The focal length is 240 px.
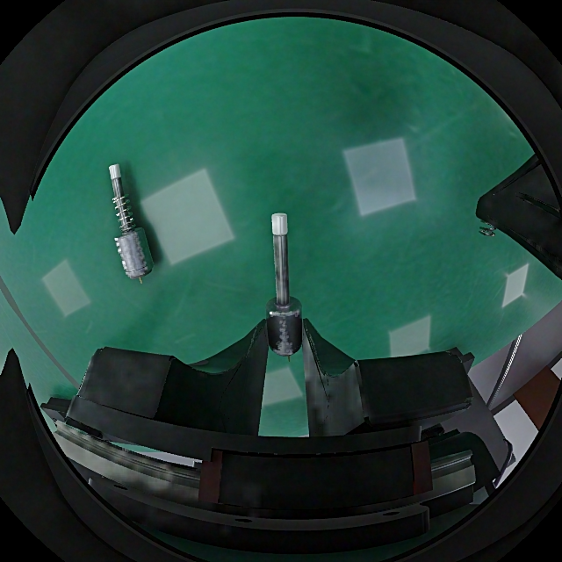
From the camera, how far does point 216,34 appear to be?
102 mm

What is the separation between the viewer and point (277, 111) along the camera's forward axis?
5.26 inches

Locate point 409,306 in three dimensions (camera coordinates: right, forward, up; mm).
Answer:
(123, 211, -25)

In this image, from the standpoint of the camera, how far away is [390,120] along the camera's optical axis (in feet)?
0.451

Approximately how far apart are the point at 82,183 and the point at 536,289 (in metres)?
0.564

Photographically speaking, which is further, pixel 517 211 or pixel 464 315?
pixel 464 315

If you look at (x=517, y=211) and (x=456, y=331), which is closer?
(x=517, y=211)

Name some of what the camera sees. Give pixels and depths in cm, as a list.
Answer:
- grey metal cylinder (283,307): 13.2 cm

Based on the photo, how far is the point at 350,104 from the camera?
0.132 meters

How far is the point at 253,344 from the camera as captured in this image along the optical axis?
0.101m

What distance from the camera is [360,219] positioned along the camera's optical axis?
171 mm

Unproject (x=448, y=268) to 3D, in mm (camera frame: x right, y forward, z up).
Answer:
(160, 195, 12)

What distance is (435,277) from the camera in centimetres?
19.9

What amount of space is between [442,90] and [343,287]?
0.628 ft

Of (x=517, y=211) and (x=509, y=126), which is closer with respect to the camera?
(x=517, y=211)

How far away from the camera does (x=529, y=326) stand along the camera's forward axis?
261 mm

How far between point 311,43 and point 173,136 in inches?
4.58

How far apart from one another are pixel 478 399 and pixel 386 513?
0.976 metres
